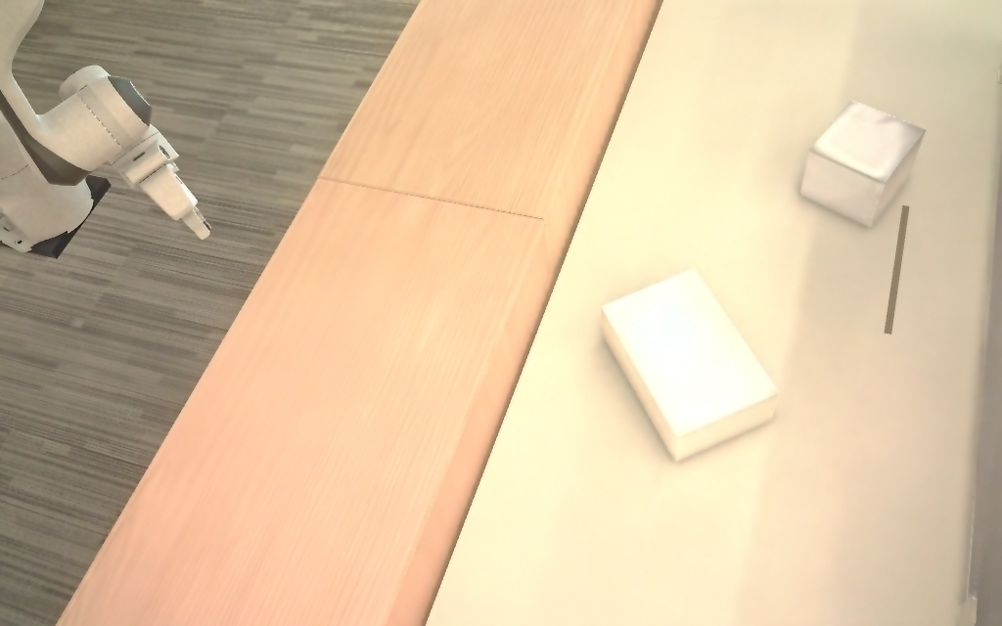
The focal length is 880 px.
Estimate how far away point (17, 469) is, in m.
2.322
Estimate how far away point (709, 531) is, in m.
1.237
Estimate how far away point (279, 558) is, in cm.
114.3
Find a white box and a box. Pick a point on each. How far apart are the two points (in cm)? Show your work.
White box: pixel (668, 355), depth ≈ 130.3 cm
Box: pixel (852, 146), depth ≈ 144.0 cm
Difference in the image plane ≈ 47.0 cm
Depth difference = 144.0 − 130.3 = 13.7 cm
Distance = √(difference in the image plane² + depth difference²) = √(47.0² + 13.7²) = 49.0 cm
